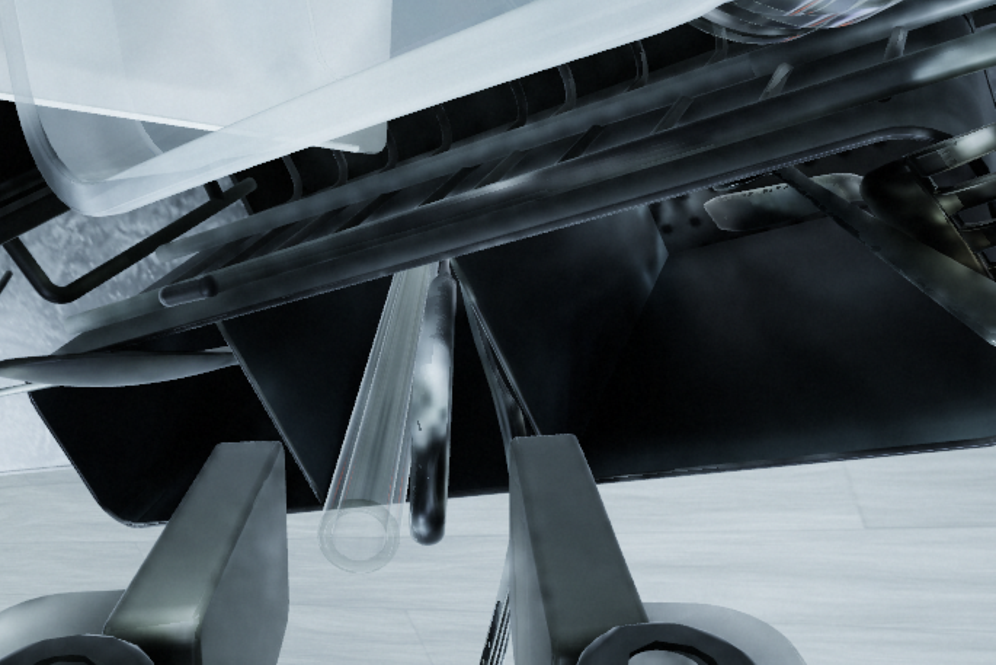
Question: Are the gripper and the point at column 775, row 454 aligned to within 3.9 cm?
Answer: Nope.

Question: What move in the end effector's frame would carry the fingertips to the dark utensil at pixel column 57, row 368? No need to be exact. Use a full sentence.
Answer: The hand-frame displacement from the fingertips to the dark utensil at pixel column 57, row 368 is 9 cm to the left, 2 cm down and 13 cm forward.

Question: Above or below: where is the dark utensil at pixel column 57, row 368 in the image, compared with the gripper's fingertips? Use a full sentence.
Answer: In the image, the dark utensil at pixel column 57, row 368 is above the gripper's fingertips.

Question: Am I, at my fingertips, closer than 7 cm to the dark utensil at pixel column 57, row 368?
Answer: Nope.

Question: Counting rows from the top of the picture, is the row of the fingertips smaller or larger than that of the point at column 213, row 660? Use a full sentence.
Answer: The row number is smaller for the fingertips.

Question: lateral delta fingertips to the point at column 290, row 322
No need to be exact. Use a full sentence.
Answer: In the left-right direction, the point at column 290, row 322 is displaced from the claw by 3 cm to the left.

